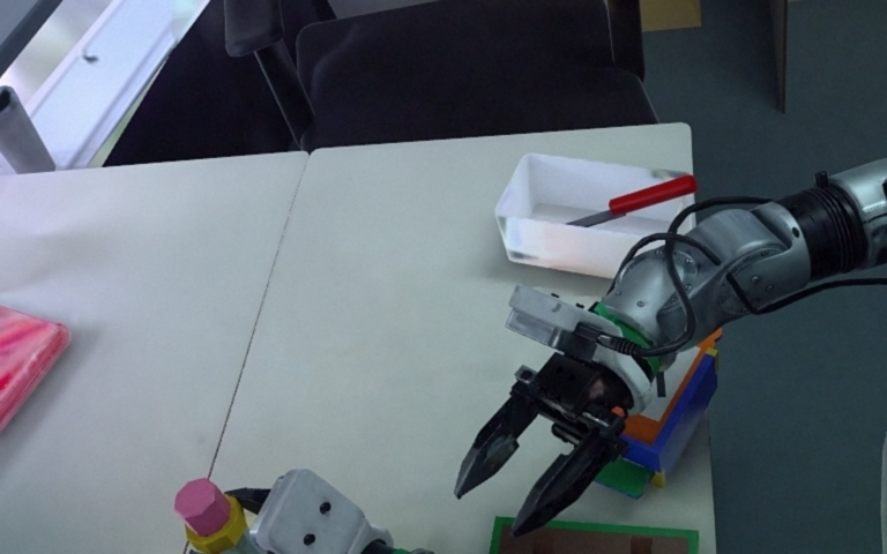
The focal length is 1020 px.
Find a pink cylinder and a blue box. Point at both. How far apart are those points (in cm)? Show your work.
Pink cylinder: at (191, 503), depth ≈ 62.5 cm
Blue box: at (657, 455), depth ≈ 70.3 cm
Difference across the image ≈ 30.1 cm
Depth difference = 70.3 - 62.5 = 7.8 cm
Straight-line distance = √(difference across the image² + depth difference²) = √(30.1² + 7.8²) = 31.1 cm
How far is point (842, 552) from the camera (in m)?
1.510
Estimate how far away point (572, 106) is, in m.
1.537
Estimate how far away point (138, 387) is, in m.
0.913
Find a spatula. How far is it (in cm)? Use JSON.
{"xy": [649, 196], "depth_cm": 85.0}
